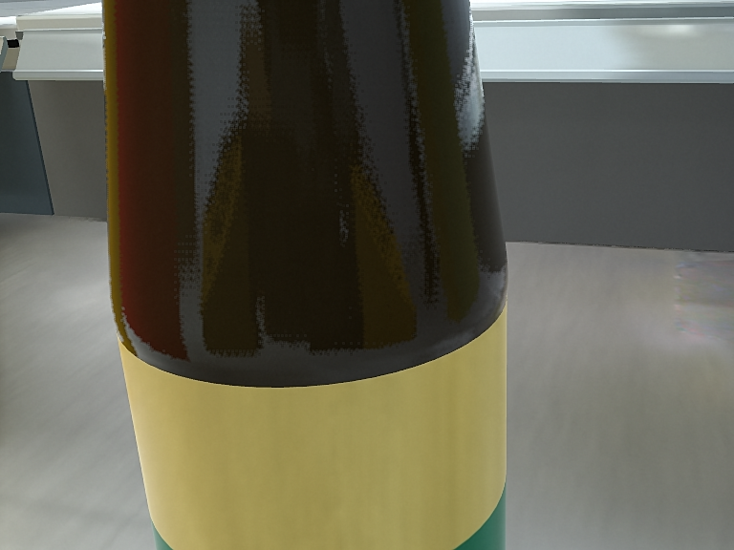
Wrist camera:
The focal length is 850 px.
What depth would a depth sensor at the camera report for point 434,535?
123 millimeters
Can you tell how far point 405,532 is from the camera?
120 millimeters
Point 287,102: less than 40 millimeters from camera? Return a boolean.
false
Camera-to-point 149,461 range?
128 millimeters
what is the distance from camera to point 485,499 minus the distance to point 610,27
-278 millimeters
